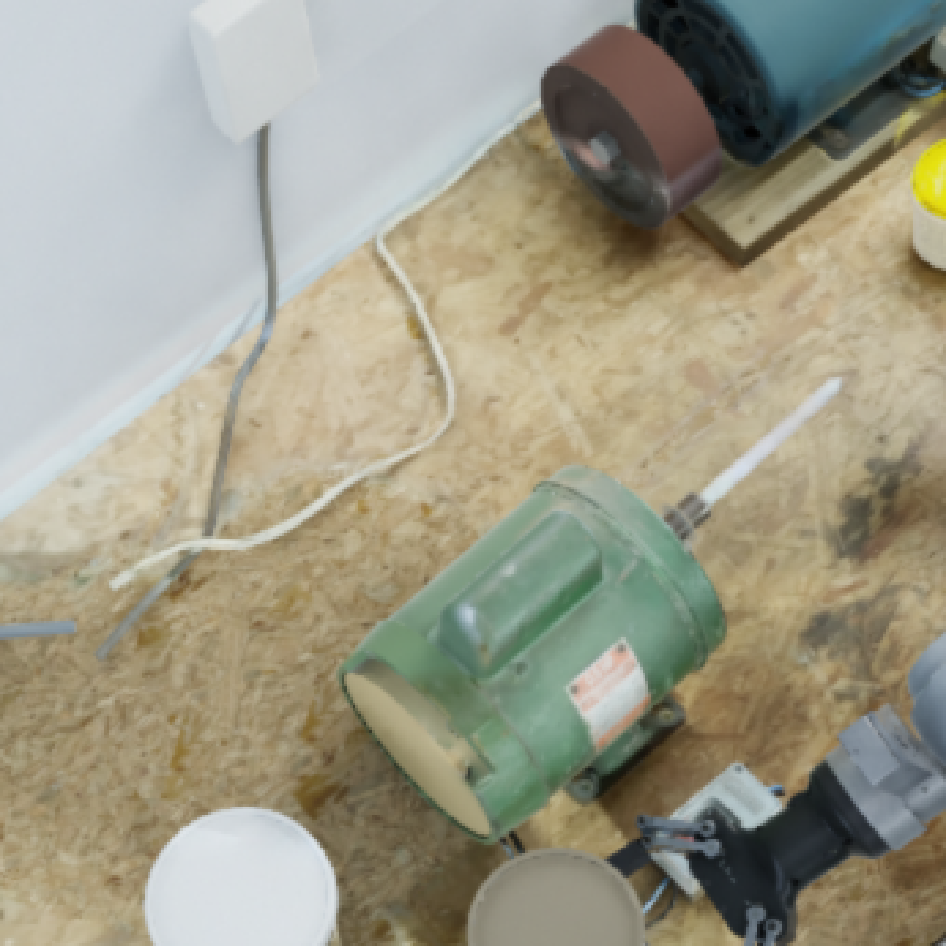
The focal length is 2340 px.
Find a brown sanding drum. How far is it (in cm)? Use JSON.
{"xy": [649, 102], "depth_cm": 167.2}
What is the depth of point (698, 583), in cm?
155.4
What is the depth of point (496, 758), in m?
1.526
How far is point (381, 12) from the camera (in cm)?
167.3
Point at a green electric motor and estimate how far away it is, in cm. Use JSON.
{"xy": [567, 665], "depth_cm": 153.2}
